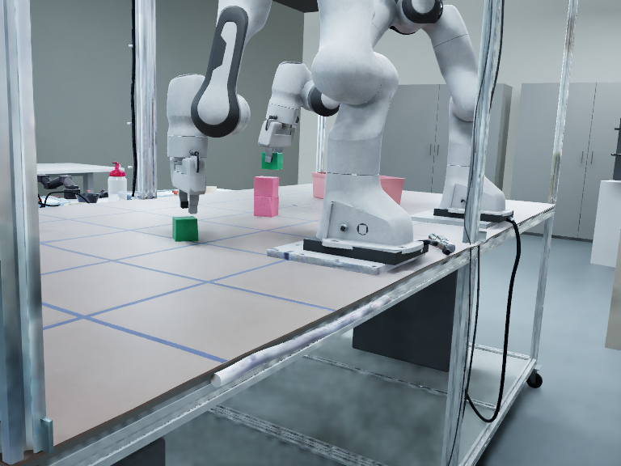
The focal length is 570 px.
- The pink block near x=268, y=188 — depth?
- 1.70 m
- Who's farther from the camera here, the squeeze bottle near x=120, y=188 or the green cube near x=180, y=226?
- the squeeze bottle
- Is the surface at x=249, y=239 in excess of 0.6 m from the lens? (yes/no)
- yes
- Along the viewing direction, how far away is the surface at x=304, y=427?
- 1.89 m
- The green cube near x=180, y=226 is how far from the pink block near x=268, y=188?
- 0.47 m
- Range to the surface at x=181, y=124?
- 1.22 m
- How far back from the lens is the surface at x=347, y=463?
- 1.68 m
